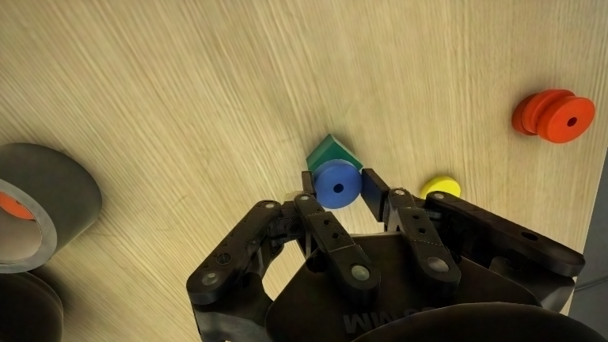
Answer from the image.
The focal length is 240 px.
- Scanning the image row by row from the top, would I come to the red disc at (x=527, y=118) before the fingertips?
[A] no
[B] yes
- [B]
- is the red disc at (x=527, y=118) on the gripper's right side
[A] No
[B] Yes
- [B]
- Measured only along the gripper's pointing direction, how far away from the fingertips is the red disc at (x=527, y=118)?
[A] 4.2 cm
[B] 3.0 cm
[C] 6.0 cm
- [B]
